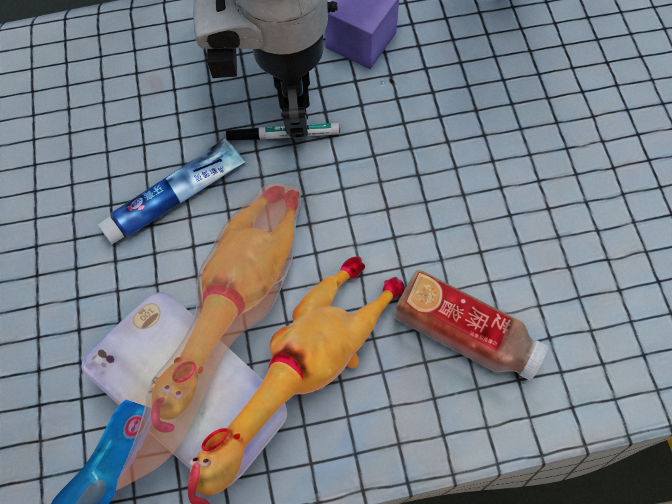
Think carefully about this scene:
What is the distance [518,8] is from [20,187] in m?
0.696

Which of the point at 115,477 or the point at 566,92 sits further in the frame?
the point at 566,92

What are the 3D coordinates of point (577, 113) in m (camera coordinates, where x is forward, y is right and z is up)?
(0.861, 0.307, 0.177)

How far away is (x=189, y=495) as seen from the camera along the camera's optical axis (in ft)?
1.786

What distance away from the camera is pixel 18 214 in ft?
2.704

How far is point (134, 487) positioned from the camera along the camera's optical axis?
0.702m

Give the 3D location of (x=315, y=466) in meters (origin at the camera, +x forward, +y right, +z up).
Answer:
(0.706, -0.021, -0.223)

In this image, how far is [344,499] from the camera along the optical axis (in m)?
0.693

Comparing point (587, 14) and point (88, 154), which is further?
point (587, 14)

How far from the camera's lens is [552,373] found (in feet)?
2.417

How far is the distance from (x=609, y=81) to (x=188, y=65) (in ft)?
1.817

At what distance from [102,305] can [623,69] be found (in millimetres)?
719

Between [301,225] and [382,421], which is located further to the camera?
[301,225]

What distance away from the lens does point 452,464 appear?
70.3 centimetres

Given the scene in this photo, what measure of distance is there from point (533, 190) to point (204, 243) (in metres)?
0.401

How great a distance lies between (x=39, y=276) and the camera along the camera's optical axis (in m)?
0.793

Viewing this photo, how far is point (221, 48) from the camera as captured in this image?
0.662m
